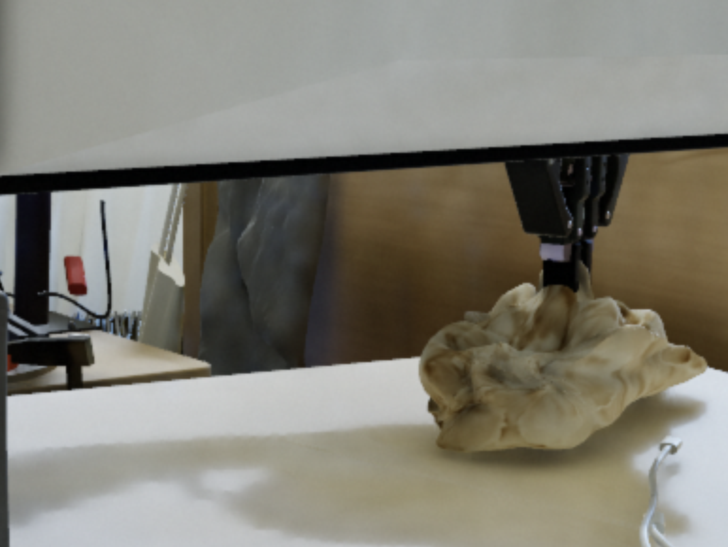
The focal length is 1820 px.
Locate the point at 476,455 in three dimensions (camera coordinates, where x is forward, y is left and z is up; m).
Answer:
(1.026, -0.063, -0.102)

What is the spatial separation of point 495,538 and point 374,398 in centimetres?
32.1

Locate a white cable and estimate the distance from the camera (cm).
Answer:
(657, 530), 83.7 cm

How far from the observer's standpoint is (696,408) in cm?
115.6

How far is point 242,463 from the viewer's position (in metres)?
1.005

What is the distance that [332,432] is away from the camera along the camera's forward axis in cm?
107.9

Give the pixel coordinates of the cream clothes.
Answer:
(564, 349)

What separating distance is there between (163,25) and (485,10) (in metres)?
0.114

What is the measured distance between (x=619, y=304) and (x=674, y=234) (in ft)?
1.142

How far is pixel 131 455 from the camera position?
40.15 inches

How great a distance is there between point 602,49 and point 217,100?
0.153m

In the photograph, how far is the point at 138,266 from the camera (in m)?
2.631

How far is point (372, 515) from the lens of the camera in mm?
901

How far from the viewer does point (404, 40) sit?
1.906 feet

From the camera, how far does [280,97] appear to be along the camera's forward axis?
22.36 inches

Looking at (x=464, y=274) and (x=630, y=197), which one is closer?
(x=630, y=197)

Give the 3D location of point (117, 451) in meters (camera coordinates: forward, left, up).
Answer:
(1.028, 0.138, -0.100)

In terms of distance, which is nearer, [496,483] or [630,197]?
[496,483]
